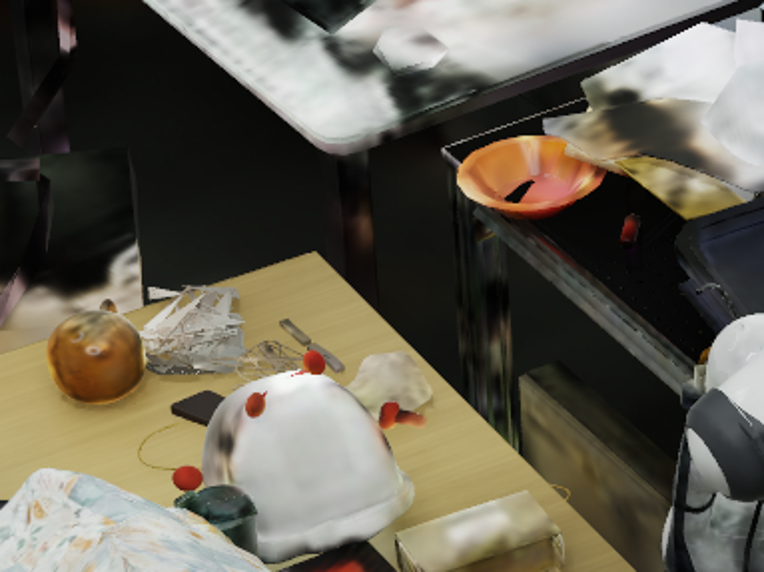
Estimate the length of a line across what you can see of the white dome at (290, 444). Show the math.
Actual span ≈ 22.4 cm
Endpoints: (231, 392), (386, 527)
Span in the image = √((386 − 231)² + (527 − 392)²) = 206 px
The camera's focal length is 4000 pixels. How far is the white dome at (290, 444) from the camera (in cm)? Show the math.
Depth = focal length × actual span ÷ span in the image = 4000 × 22.4 ÷ 206 = 435.0 cm
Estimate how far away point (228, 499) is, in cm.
424.8
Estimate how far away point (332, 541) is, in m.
4.302
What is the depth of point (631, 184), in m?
4.799
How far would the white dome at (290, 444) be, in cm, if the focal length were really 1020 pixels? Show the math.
Depth = focal length × actual span ÷ span in the image = 1020 × 22.4 ÷ 206 = 110.9 cm
